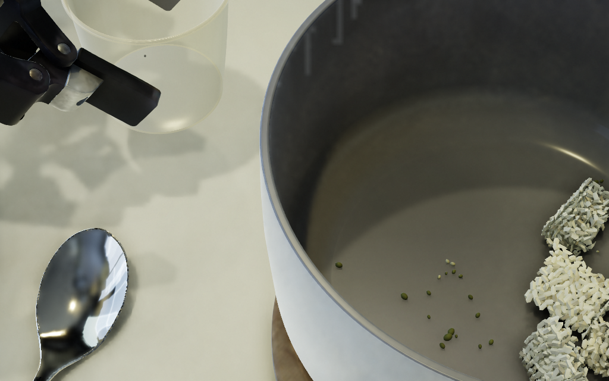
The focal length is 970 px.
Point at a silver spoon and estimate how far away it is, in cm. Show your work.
Position in the image: (99, 275)
Endpoints: (68, 366), (95, 228)
Apparent span = √((95 - 68)² + (366 - 228)²) = 141 px
Physical span ≈ 6.1 cm
Depth = focal length × physical span / apparent span = 970 × 6.1 / 141 = 42.0 cm
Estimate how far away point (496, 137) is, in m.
0.462
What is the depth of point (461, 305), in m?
0.414
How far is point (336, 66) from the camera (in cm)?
40.3
